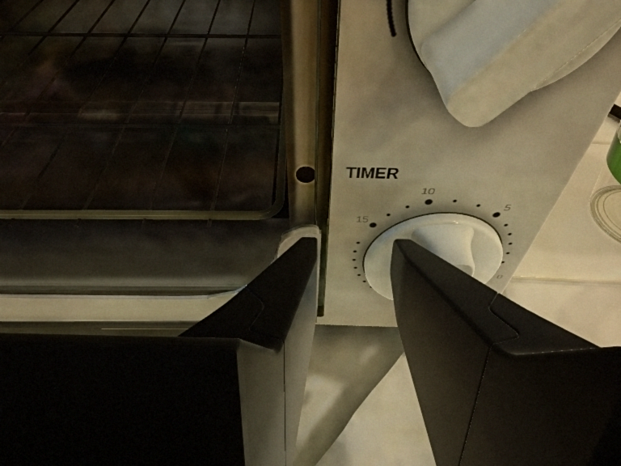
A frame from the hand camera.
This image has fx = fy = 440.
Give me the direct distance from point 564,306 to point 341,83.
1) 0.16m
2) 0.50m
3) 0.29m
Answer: 1
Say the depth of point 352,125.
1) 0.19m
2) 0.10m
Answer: 2
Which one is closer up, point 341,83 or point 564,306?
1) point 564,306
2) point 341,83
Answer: 2
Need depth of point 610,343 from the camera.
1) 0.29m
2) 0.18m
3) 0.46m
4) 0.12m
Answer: 2
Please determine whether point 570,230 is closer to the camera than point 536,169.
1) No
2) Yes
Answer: 1
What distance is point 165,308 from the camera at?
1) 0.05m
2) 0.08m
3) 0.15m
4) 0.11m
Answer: 3
